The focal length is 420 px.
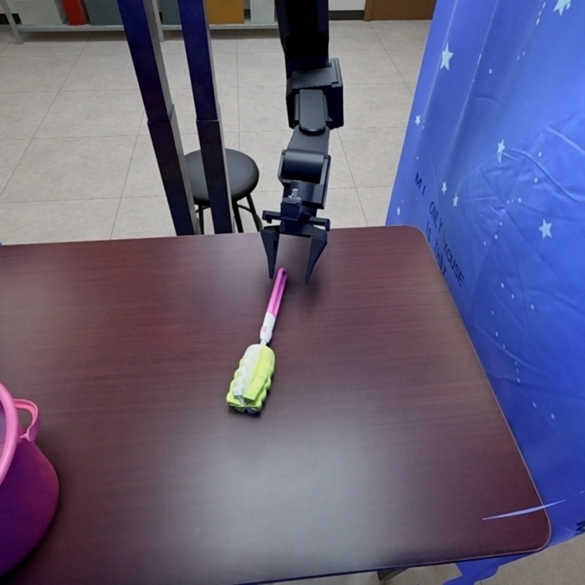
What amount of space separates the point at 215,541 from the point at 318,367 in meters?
0.278

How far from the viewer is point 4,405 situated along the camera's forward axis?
16.90 inches

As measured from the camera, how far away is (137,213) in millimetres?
2035

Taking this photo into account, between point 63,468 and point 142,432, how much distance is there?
0.107 metres

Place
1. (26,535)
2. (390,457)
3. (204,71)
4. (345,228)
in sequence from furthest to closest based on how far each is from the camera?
(345,228)
(204,71)
(390,457)
(26,535)

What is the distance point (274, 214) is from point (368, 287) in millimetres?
250

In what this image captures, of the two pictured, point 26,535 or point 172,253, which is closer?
point 26,535

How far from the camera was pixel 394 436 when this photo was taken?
599mm

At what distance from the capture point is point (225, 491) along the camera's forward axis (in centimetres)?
54.7

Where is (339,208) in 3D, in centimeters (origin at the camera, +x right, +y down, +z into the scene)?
(23.2, -41.7, 208.7)

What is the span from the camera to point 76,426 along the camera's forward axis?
599mm

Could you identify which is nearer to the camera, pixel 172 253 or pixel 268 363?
pixel 268 363

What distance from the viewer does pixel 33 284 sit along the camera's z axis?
0.768 meters

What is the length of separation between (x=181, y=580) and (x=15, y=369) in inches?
16.11

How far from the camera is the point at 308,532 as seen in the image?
1.702ft

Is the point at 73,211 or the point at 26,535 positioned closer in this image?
the point at 26,535

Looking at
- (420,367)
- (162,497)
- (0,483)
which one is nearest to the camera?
(0,483)

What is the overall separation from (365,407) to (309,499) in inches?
6.07

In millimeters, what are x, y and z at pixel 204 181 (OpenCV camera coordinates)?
(-303, -379, 1439)

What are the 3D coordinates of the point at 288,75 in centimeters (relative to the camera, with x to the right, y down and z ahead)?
(-0.8, -42.3, 81.6)

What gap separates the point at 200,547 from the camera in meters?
0.506

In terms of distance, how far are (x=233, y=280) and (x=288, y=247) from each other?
0.448 feet

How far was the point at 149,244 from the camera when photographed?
0.841 m
